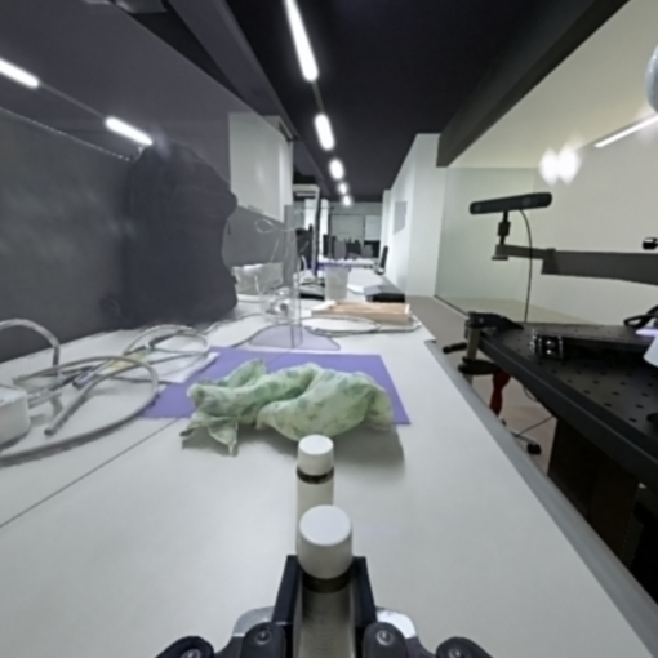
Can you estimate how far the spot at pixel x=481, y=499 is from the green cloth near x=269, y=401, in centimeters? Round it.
about 21 cm

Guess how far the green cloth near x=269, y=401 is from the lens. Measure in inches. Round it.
about 14 in

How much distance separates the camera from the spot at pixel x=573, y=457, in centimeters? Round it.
about 43 cm

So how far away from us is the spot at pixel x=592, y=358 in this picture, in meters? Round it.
about 0.46 m

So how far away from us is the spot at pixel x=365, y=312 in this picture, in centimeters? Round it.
about 91 cm

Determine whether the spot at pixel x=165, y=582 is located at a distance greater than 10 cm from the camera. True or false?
true

